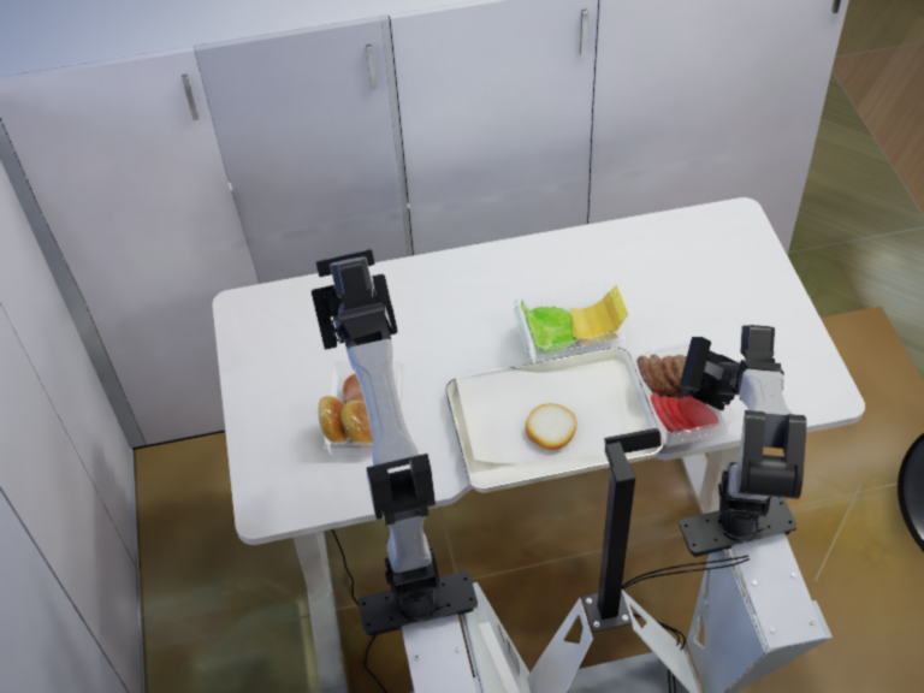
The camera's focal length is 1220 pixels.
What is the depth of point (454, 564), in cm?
305.3
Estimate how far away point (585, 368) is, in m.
2.380
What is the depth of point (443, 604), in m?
2.096
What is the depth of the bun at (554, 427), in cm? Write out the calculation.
Physical size ≈ 9.1 cm
Edge pixels: (529, 415), (572, 436)
Apparent size = sqrt((572 - 529)^2 + (436 - 415)^2) = 48 px
Distance = focal length * physical size / apparent size = 1220 * 9.1 / 48 = 231.3 cm
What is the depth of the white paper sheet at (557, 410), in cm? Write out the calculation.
Physical size ≈ 29.7 cm
Edge pixels: (464, 419), (619, 405)
Apparent size = sqrt((619 - 464)^2 + (419 - 405)^2) = 156 px
Distance = focal length * physical size / apparent size = 1220 * 29.7 / 156 = 232.3 cm
